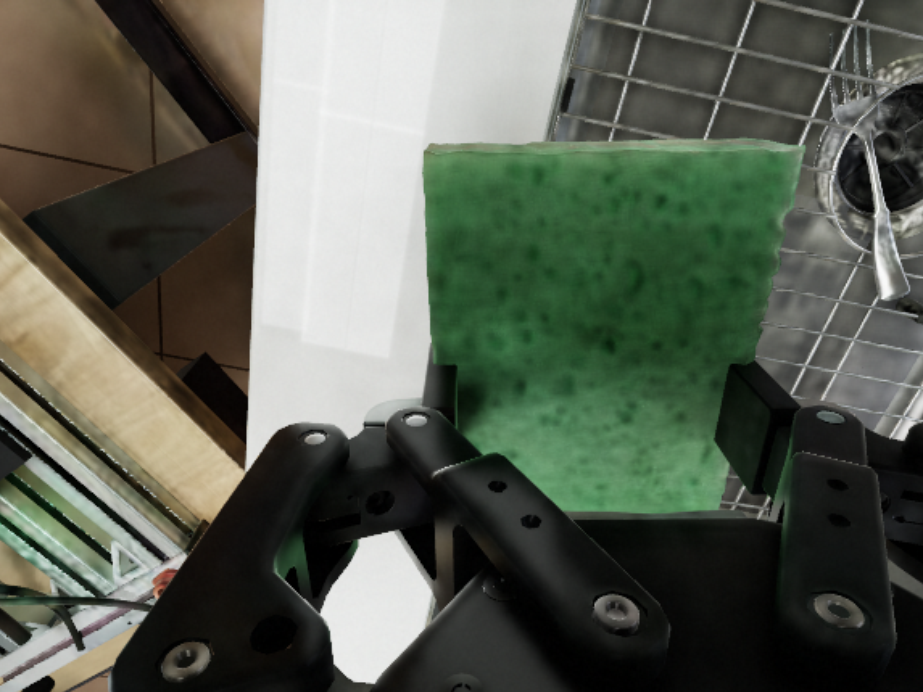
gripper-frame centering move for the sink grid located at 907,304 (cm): 30 right, 9 down
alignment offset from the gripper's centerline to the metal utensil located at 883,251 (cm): 26 right, 4 down
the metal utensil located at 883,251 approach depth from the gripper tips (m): 0.27
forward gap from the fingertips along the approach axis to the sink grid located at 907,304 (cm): 29
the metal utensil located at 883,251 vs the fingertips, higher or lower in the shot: higher
